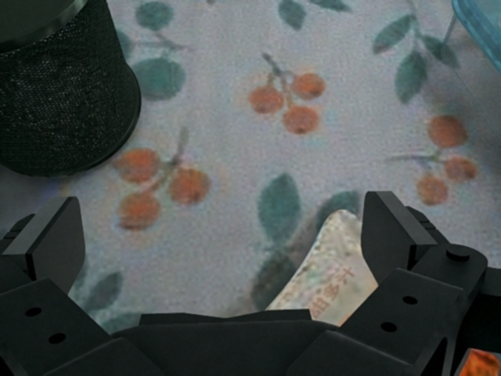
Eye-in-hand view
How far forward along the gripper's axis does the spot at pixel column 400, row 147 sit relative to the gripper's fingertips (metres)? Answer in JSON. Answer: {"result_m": 0.114}
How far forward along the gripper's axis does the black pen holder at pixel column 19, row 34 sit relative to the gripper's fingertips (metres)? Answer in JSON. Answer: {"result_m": 0.037}
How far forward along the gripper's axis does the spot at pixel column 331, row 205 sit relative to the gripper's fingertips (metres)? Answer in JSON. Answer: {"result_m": 0.090}
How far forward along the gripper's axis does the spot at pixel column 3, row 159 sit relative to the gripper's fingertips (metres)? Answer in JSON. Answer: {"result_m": 0.103}
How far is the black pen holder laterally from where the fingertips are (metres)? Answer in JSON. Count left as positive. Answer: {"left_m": 0.068}
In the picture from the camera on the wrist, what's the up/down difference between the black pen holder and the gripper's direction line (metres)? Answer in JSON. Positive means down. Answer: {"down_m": -0.052}
